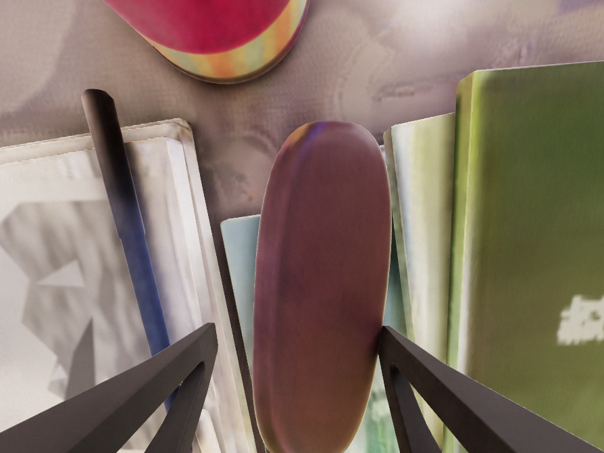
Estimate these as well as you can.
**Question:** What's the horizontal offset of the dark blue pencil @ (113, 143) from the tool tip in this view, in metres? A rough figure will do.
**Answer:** left: 0.06 metres

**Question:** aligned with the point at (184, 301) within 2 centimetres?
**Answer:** no

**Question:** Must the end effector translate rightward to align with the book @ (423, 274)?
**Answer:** yes

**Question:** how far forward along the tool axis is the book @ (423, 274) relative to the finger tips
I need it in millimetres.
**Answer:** 17 millimetres

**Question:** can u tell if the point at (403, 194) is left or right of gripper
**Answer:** right

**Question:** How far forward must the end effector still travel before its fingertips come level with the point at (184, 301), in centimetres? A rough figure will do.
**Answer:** 1 centimetre

